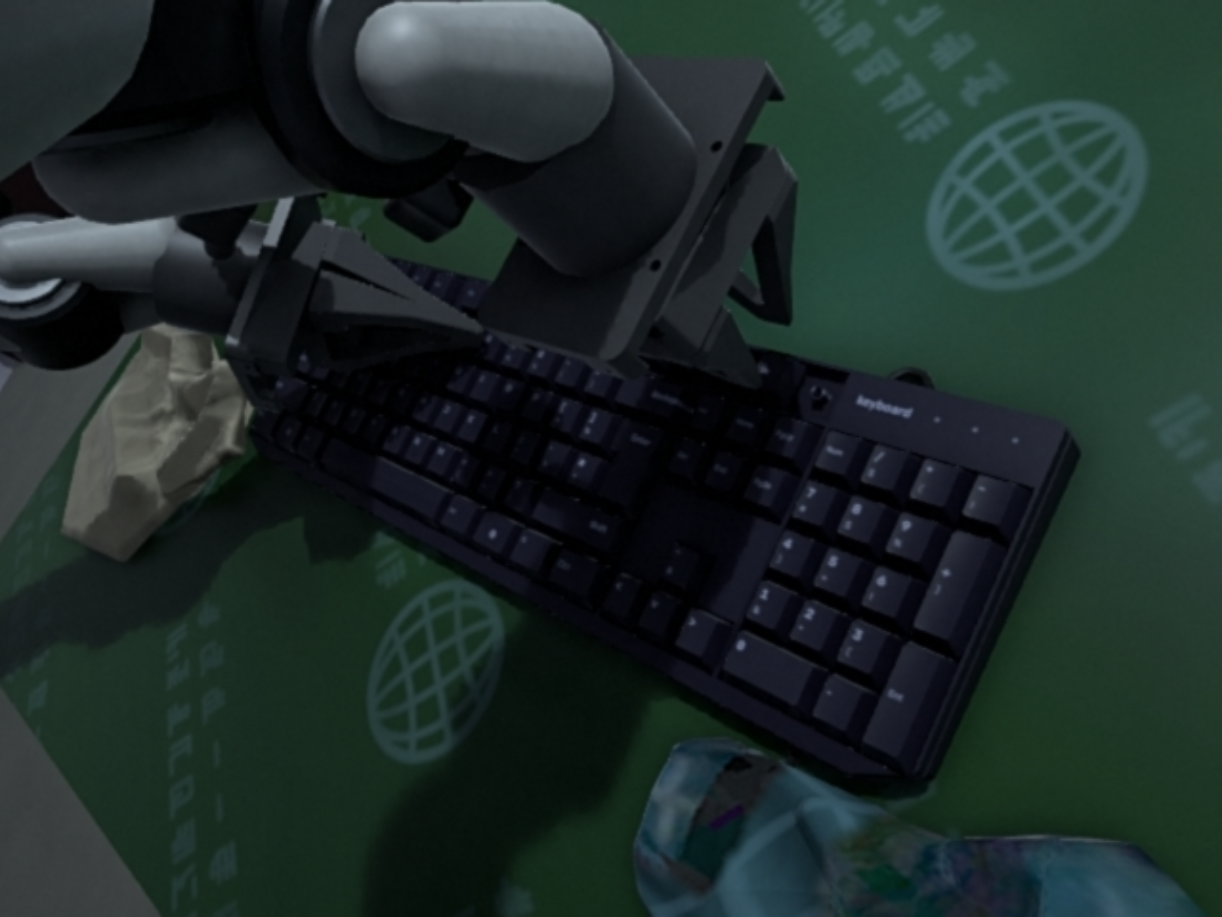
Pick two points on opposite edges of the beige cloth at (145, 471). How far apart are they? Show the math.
Real size ≈ 14.7 cm
Edge pixels: (99, 552), (216, 351)
Apparent size = √((216 - 99)² + (552 - 351)²) = 233 px
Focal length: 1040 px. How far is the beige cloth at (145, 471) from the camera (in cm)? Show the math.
Depth = focal length · real size / apparent size = 1040 · 14.7 / 233 = 65.6 cm
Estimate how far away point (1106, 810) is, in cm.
30.0
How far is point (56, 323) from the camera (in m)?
0.456
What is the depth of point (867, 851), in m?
0.324
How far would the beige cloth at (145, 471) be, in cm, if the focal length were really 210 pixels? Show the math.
Depth = focal length · real size / apparent size = 210 · 14.7 / 233 = 13.2 cm
